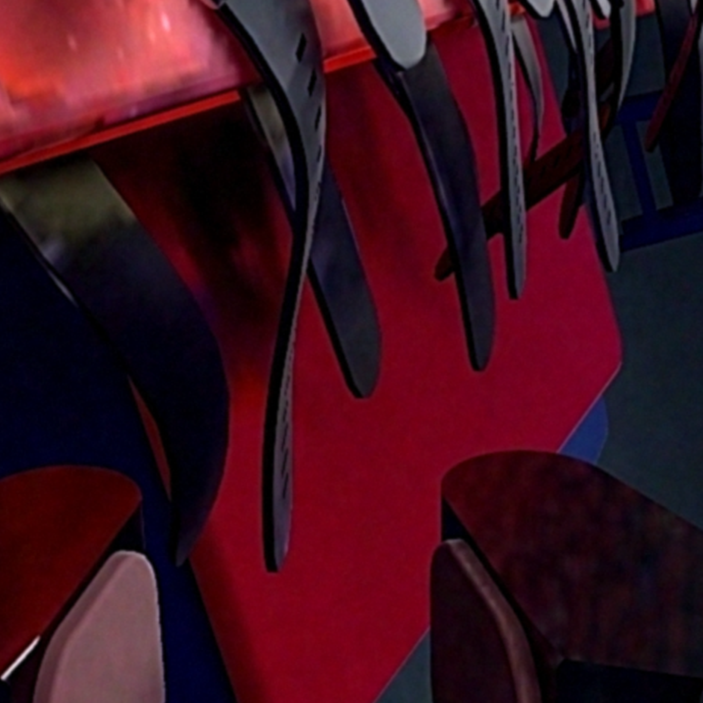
nearer to lens (pixel (137, 620) / pixel (428, 390))	Pixel (137, 620).
closer: pixel (35, 605) or pixel (6, 237)	Pixel (35, 605).
pixel (200, 481) vs pixel (367, 697) farther	Pixel (367, 697).
depth reading for pixel (587, 362)	91.1 cm.
